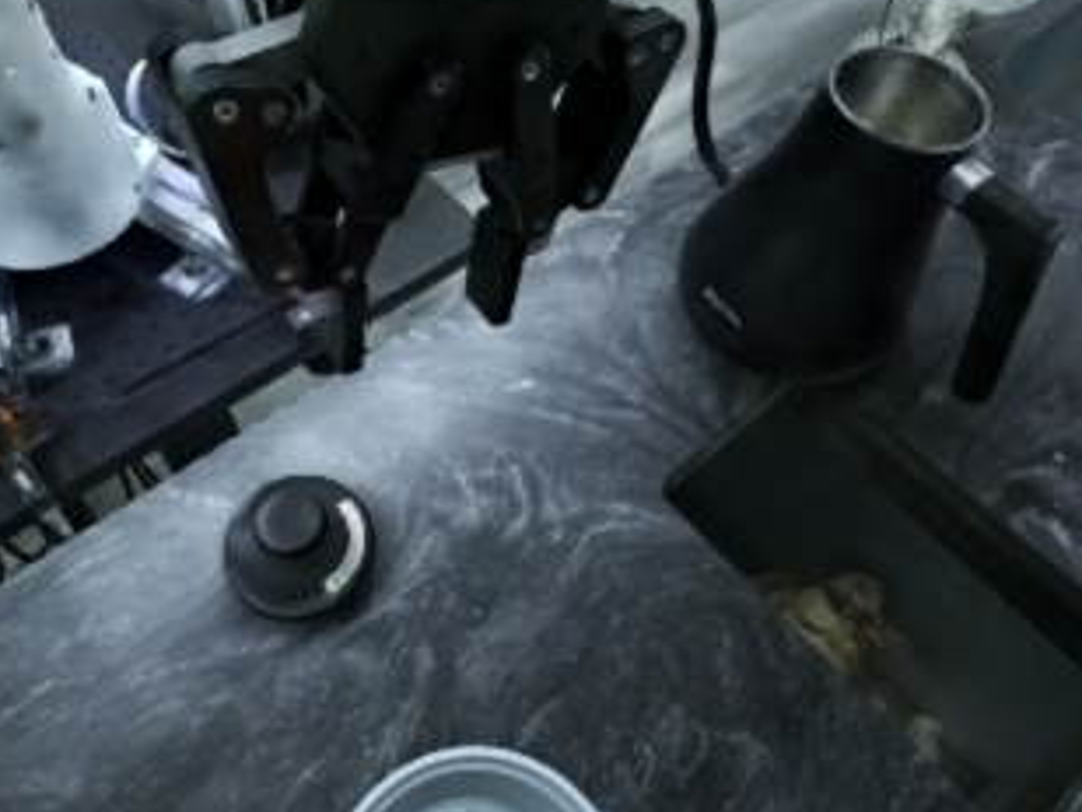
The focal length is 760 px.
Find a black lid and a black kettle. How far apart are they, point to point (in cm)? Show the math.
Black lid: pixel (271, 533), depth ≈ 37.1 cm
Black kettle: pixel (817, 197), depth ≈ 39.9 cm
Difference in the image plane ≈ 33.0 cm
Depth difference = 39.9 - 37.1 = 2.8 cm
Distance = sqrt(difference in the image plane^2 + depth difference^2) = sqrt(33.0^2 + 2.8^2) = 33.1 cm
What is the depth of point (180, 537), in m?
0.417
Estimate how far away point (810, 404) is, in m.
0.510
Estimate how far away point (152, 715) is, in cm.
37.2
